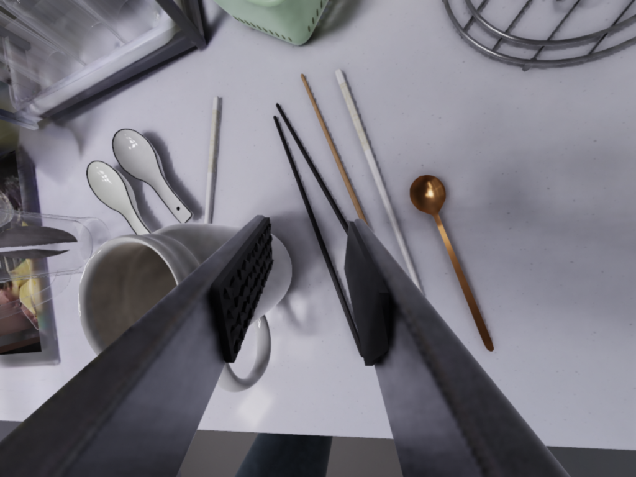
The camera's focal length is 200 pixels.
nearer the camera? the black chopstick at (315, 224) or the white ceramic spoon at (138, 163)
black chopstick
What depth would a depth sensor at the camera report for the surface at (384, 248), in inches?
2.5
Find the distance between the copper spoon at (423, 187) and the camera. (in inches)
6.5
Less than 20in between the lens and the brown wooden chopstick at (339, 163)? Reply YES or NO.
YES
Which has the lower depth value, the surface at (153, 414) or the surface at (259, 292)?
surface at (153, 414)
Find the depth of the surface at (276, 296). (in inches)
6.4
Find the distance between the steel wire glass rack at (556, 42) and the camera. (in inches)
5.5
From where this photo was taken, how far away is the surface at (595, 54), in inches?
5.3
